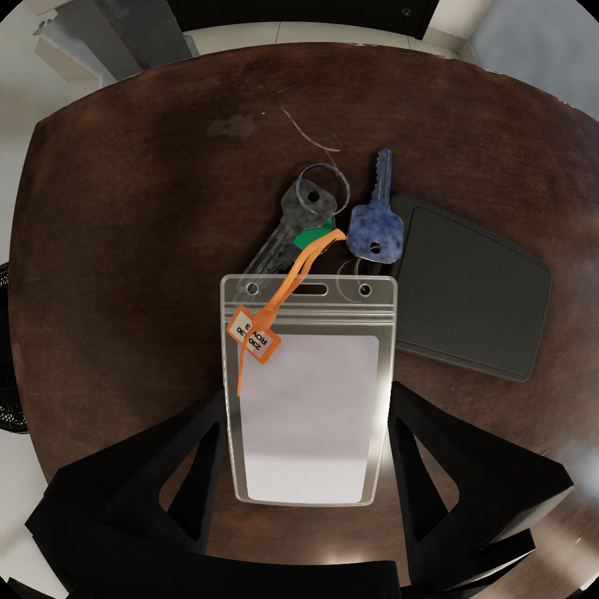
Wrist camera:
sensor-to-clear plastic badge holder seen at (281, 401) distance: 10.6 centimetres
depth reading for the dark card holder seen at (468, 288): 10.8 centimetres
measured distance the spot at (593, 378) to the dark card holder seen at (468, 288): 14.4 centimetres
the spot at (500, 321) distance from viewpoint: 10.8 centimetres
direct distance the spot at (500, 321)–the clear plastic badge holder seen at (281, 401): 10.6 centimetres
